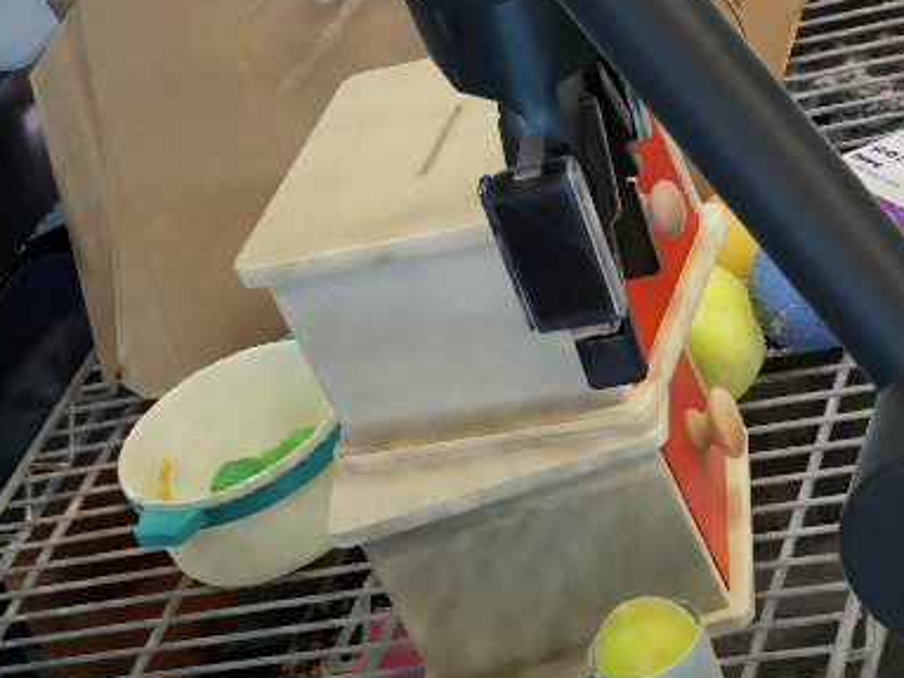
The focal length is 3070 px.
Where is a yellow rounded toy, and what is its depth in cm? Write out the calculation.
Location: (636, 650)
Endpoints: (597, 639), (695, 639)
Apparent size = 695 - 597 = 98 px
True size ≈ 3.8 cm
Distance from the camera = focal length * true size / apparent size = 3070 * 3.8 / 98 = 119.0 cm
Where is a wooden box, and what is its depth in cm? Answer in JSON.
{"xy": [496, 561], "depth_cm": 128.8}
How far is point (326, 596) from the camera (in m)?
1.442
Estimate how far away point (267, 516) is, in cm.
144.5
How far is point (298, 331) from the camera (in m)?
1.271
